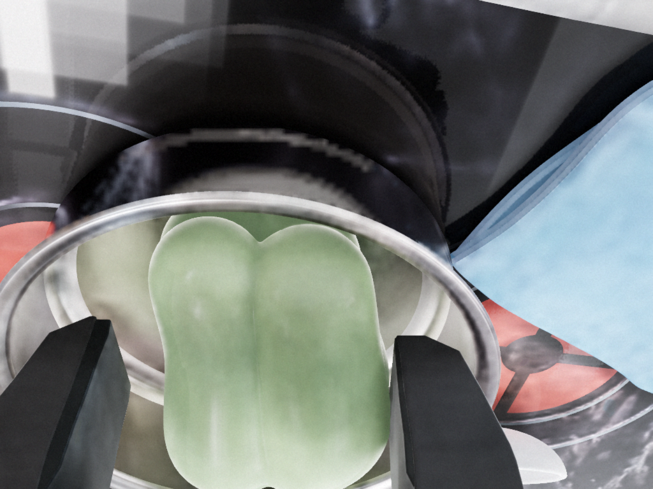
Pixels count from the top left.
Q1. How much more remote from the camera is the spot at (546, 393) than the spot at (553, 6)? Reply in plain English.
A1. The spot at (546, 393) is more remote from the camera than the spot at (553, 6) by 0.072m.

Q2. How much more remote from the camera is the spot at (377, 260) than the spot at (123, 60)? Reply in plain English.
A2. The spot at (377, 260) is more remote from the camera than the spot at (123, 60) by 0.030m.

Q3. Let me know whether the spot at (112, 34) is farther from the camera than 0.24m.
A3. No.

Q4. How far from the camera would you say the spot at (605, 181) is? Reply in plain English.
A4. By my estimate, the spot at (605, 181) is 0.131m from the camera.

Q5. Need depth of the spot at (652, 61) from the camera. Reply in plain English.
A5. The camera sees the spot at (652, 61) at a depth of 0.122m.

